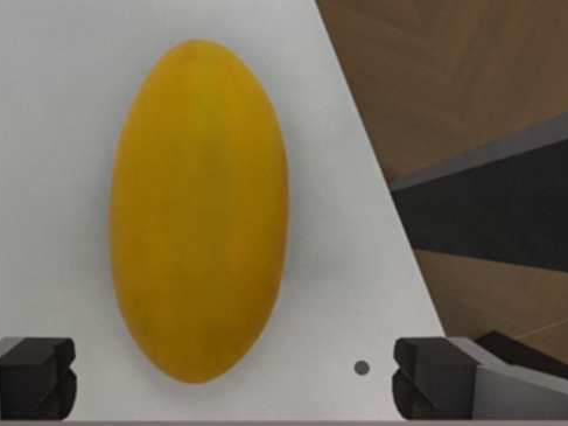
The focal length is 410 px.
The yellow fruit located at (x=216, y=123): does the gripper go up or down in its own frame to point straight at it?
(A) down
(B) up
B
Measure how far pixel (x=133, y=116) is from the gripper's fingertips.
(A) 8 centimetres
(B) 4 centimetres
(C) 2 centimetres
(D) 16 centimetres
A
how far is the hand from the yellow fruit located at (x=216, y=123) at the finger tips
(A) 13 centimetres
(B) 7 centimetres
B
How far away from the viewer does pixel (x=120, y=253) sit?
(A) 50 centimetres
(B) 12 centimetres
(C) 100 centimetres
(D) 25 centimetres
B
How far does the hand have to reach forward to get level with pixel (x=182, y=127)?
3 centimetres
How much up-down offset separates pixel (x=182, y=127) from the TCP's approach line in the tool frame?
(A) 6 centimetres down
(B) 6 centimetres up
B
